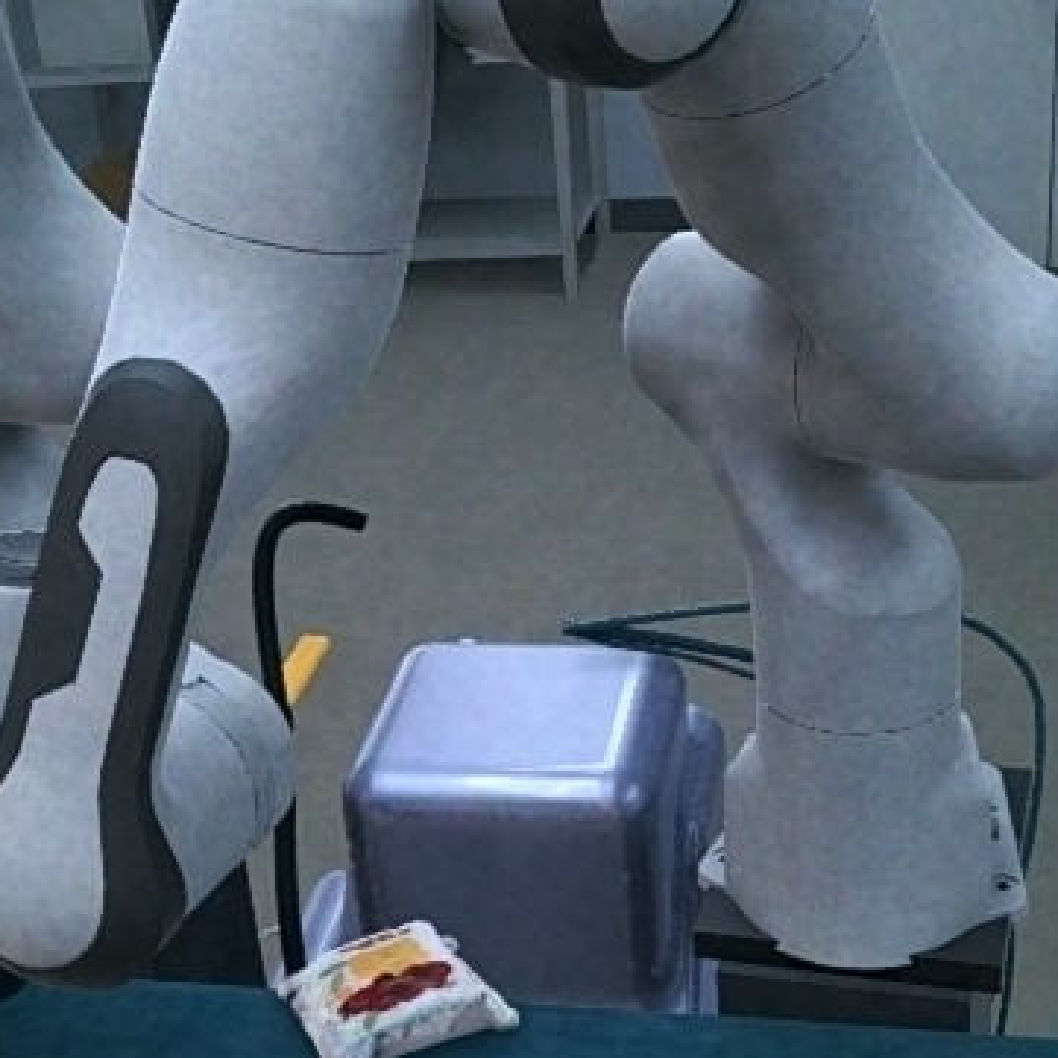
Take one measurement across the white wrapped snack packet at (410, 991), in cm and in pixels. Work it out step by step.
Actual size ≈ 9.7 cm
Edge pixels: (304, 1026), (471, 972)
Size in pixels = √((471 − 304)² + (1026 − 972)²) = 176 px
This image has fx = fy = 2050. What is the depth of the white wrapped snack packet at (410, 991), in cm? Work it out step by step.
Depth = focal length × actual size ÷ size in pixels = 2050 × 9.7 ÷ 176 = 113.0 cm
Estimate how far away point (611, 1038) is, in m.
1.103
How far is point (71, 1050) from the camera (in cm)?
113.4
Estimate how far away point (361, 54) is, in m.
0.735
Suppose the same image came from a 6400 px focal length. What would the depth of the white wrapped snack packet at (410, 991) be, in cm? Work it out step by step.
Depth = focal length × actual size ÷ size in pixels = 6400 × 9.7 ÷ 176 = 352.7 cm
